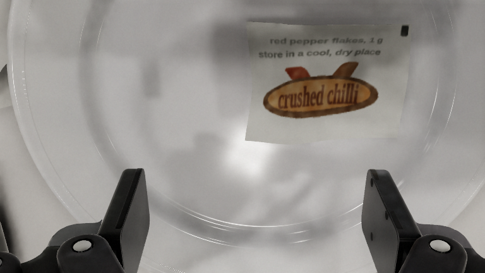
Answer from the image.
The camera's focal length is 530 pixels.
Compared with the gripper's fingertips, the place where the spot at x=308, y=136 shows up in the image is higher.
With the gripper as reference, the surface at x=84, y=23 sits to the left.
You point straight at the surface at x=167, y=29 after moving 32 mm left and 41 mm up.
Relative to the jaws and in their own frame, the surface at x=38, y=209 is 93 mm left, 38 mm down and 42 mm forward.
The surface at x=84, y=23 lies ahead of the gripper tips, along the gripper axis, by 36 mm.
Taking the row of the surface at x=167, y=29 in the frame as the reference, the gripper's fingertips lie below it.
